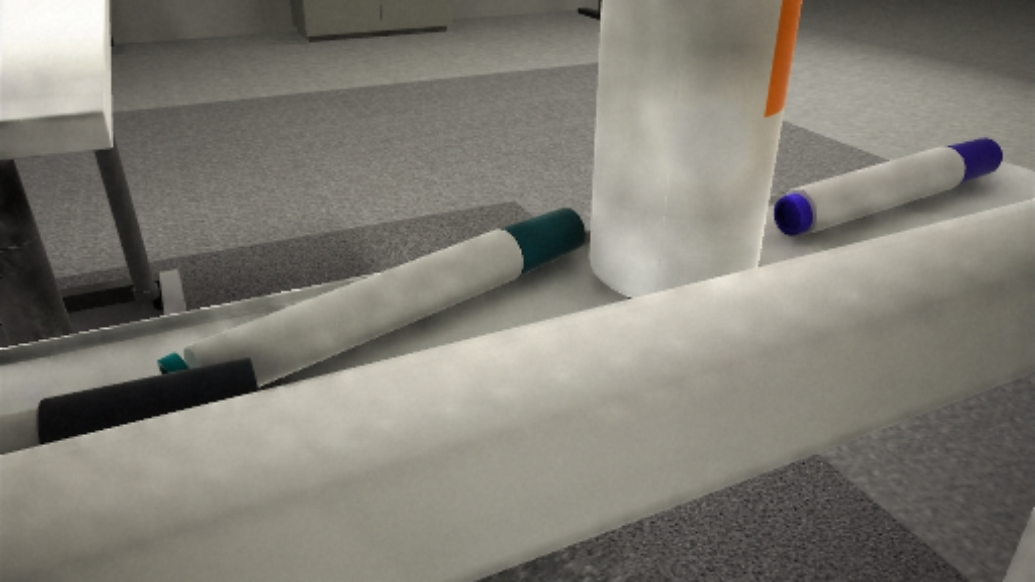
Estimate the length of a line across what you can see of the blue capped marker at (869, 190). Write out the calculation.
Actual size ≈ 1.5 cm
Edges: (863, 170), (875, 211)
Size in the image = √((875 - 863)² + (211 - 170)²) = 43 px
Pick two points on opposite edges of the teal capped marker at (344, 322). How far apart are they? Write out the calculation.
Actual size ≈ 1.5 cm
Edges: (333, 291), (353, 345)
Size in the image = √((353 - 333)² + (345 - 291)²) = 58 px
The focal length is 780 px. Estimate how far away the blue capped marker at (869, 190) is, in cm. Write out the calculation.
Depth = focal length × actual size / size in the image = 780 × 1.5 / 43 = 27.2 cm
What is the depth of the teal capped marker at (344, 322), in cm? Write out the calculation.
Depth = focal length × actual size / size in the image = 780 × 1.5 / 58 = 20.2 cm
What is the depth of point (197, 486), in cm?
13.4
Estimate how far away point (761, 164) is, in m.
0.208
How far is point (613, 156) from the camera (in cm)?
21.3
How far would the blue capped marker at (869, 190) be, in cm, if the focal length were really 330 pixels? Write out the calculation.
Depth = focal length × actual size / size in the image = 330 × 1.5 / 43 = 11.5 cm
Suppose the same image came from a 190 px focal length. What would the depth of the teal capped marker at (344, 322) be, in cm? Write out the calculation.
Depth = focal length × actual size / size in the image = 190 × 1.5 / 58 = 4.9 cm
